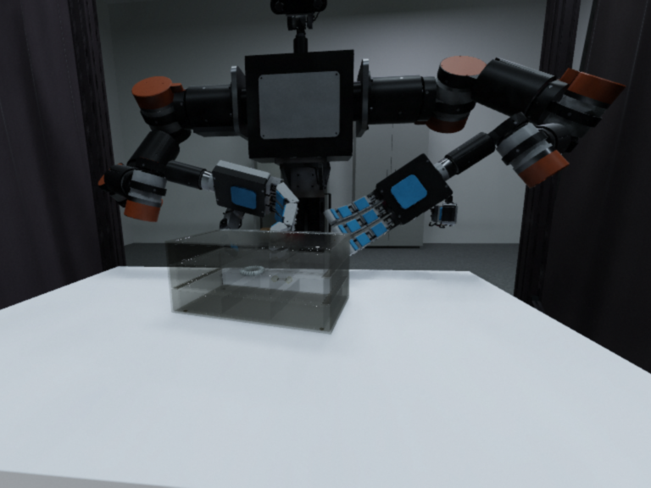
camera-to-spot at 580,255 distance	172.9cm
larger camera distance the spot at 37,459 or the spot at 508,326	the spot at 508,326
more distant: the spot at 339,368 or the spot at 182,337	the spot at 182,337
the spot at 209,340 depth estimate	34.9cm
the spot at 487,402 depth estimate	26.4cm
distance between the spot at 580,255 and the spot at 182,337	201.1cm
